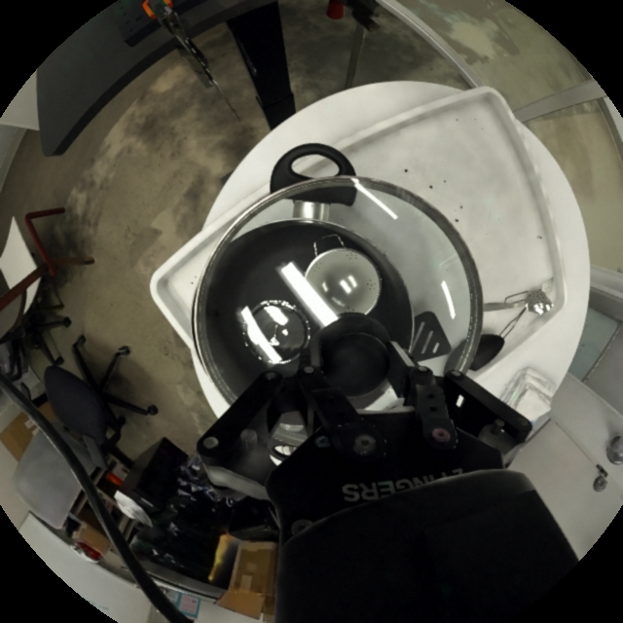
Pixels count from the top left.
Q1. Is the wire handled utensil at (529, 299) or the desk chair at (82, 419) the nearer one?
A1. the wire handled utensil

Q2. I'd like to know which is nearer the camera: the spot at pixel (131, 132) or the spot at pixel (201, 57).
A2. the spot at pixel (201, 57)

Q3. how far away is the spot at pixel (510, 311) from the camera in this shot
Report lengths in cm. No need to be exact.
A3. 36 centimeters

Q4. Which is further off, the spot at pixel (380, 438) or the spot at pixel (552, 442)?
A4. the spot at pixel (552, 442)

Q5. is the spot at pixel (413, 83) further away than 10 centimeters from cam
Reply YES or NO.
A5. YES

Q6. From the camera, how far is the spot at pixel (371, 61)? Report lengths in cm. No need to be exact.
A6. 73 centimeters

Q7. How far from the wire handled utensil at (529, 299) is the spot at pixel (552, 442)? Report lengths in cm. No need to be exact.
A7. 87 centimeters

